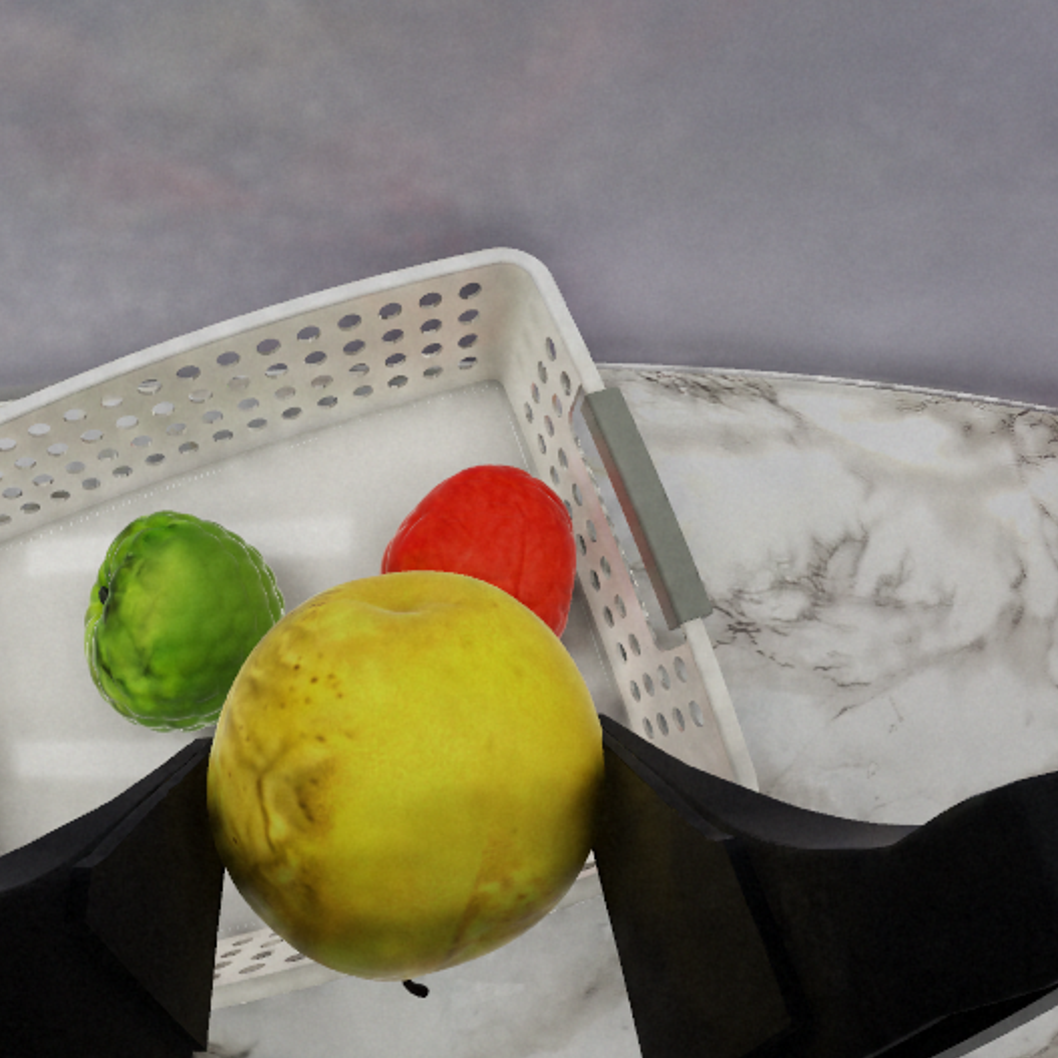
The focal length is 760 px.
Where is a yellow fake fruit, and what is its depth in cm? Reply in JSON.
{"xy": [386, 721], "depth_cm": 10.7}
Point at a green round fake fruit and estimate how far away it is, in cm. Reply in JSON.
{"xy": [179, 585], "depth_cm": 22.8}
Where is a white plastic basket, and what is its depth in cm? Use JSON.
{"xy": [314, 533], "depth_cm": 30.4}
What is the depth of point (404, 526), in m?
0.25
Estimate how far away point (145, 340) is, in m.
0.31
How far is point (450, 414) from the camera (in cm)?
31.5
